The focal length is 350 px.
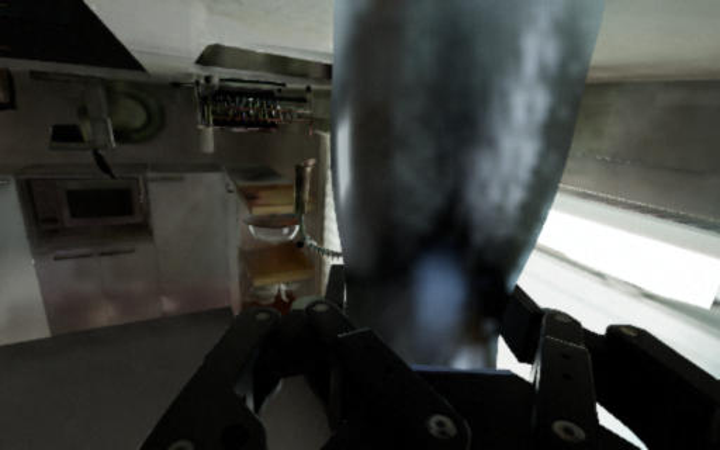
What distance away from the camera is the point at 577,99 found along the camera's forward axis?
0.326 feet

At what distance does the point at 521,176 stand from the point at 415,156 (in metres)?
0.029

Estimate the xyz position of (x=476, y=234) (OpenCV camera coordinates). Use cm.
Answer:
(3.3, 0.3, 10.1)

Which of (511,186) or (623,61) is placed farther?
(623,61)

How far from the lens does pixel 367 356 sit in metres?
0.089

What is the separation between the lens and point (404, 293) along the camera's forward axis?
0.116 meters

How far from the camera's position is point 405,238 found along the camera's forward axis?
0.346 feet

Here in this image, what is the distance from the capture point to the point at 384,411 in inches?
3.03

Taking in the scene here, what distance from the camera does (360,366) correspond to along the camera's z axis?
8.6cm

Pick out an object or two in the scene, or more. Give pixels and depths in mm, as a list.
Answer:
- dish rack (218,100): 1368 mm

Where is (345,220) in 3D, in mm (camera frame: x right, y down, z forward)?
(-5, -2, 122)

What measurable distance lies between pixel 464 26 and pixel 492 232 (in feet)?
0.178

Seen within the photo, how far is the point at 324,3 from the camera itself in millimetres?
226

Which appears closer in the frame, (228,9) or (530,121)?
(530,121)

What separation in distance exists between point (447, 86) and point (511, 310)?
0.316 feet

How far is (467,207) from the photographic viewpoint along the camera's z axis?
0.097 m

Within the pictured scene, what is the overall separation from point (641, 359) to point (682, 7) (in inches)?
7.63

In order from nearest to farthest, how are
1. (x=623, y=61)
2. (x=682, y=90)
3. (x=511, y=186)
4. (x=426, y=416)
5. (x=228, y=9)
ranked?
(x=426, y=416) < (x=511, y=186) < (x=228, y=9) < (x=623, y=61) < (x=682, y=90)
